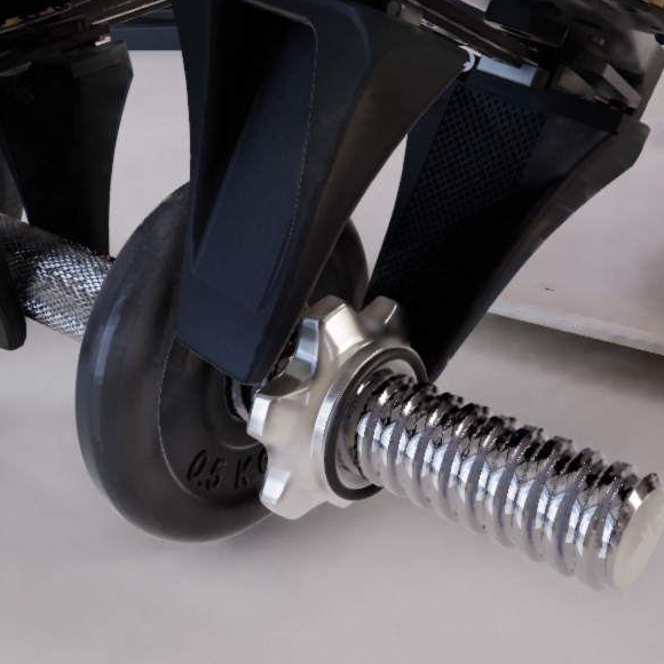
| nearest to cam (the silver nut located at (302, 418)|the point at (465, 561)) | silver nut located at (302, 418) |
| estimated depth of the silver dumbbell bar located at (502, 456) (millimeters) | 207 |
| nearest to cam (the point at (605, 521)|the point at (30, 14)) | point at (605, 521) |
| d(the silver dumbbell bar located at (502, 456), the silver nut located at (302, 418)) (millimeters) | 42 |
| the point at (315, 582) camera distance (millimeters) | 260 |
